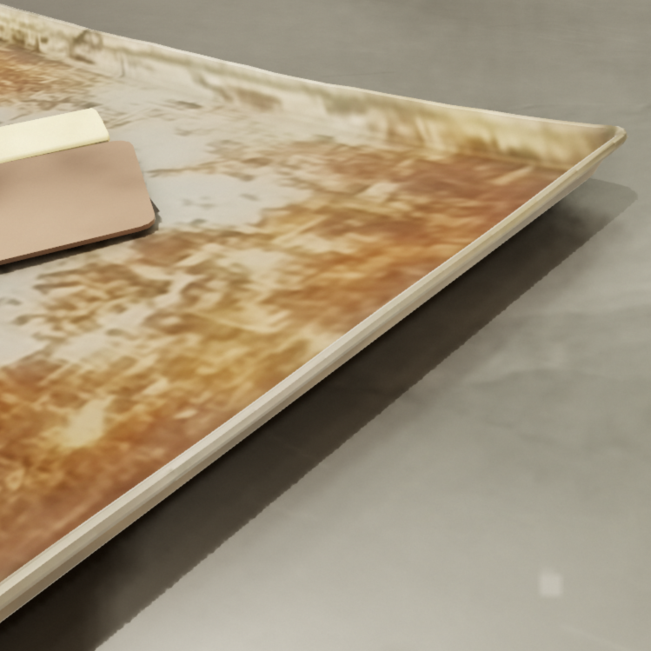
**Question:** How much is the distance from pixel <44, 358> to pixel <626, 183>, in cm? Roughly is fine. Leave out the unit.
**Answer:** 24

**Question:** How much is the distance from pixel <106, 286> to pixel <25, 328>, in cm? Roughly is fine. Leave out the unit.
**Answer:** 3

**Question:** How much is the distance from pixel <276, 283> to pixel <333, 248>, in cm? Roughly is fine. Leave out the unit.
**Answer:** 3

